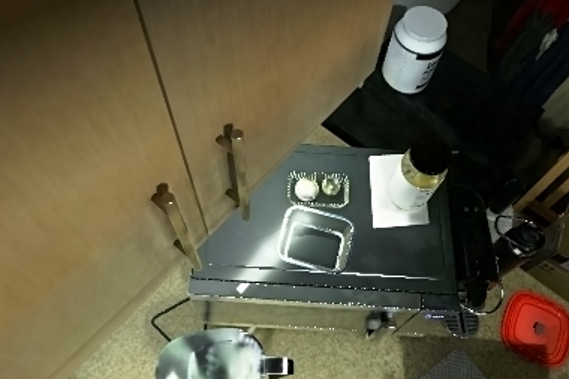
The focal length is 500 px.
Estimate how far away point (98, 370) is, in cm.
115.7
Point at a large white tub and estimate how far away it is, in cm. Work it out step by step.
Position in the image: (406, 69)
Endpoints: (395, 89), (432, 8)
Apparent span = √((432 - 395)² + (89 - 8)²) = 89 px
True span ≈ 25.7 cm
Distance = focal length · true span / apparent span = 500 · 25.7 / 89 = 144.4 cm
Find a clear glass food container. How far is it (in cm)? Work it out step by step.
Position in the image: (331, 237)
Endpoints: (281, 230), (351, 249)
Apparent span = √((351 - 281)² + (249 - 230)²) = 73 px
True span ≈ 13.7 cm
Distance = focal length · true span / apparent span = 500 · 13.7 / 73 = 93.8 cm
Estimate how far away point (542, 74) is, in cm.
176.5
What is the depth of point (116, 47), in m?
0.32
